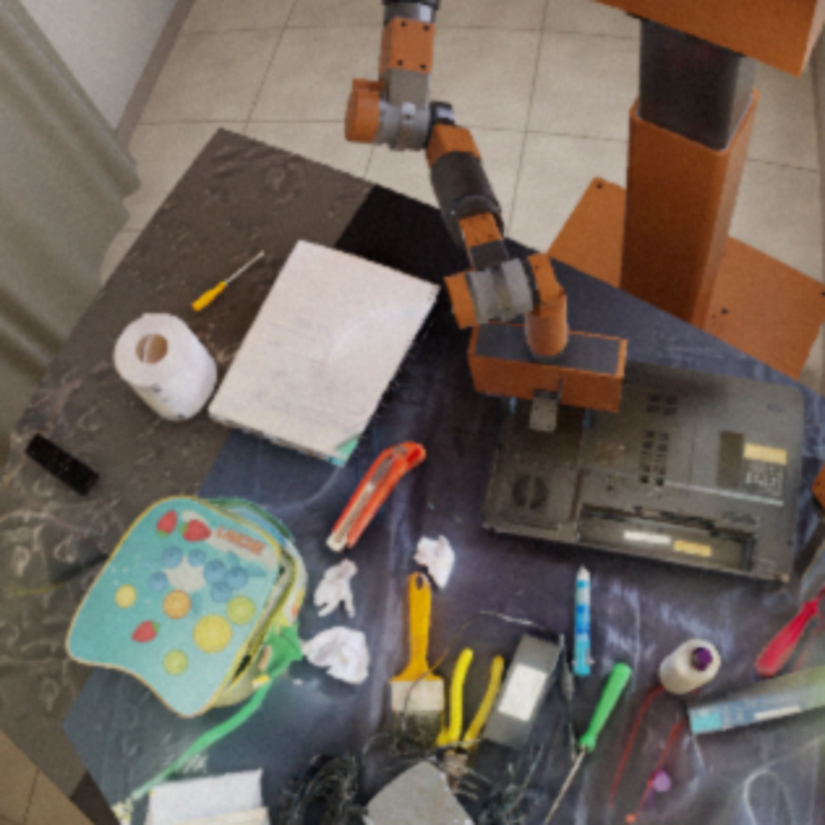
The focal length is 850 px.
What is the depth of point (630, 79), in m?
1.967
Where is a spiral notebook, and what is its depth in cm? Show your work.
Location: (366, 325)
Edges: (279, 444), (373, 264)
Span in pixels = √((373 − 279)² + (444 − 264)²) = 203 px
Actual span ≈ 28.1 cm
Depth = focal length × actual span / span in pixels = 850 × 28.1 / 203 = 117.7 cm
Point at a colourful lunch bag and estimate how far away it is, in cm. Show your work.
Location: (186, 591)
Edges: (112, 553), (302, 655)
Span in pixels = √((302 − 112)² + (655 − 553)²) = 216 px
Actual span ≈ 25.4 cm
Depth = focal length × actual span / span in pixels = 850 × 25.4 / 216 = 100.0 cm
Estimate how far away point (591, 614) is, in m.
0.948
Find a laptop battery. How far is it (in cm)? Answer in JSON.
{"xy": [784, 693], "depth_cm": 83.3}
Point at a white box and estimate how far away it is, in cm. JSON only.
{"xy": [186, 800], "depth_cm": 100.8}
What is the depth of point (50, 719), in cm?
111.9
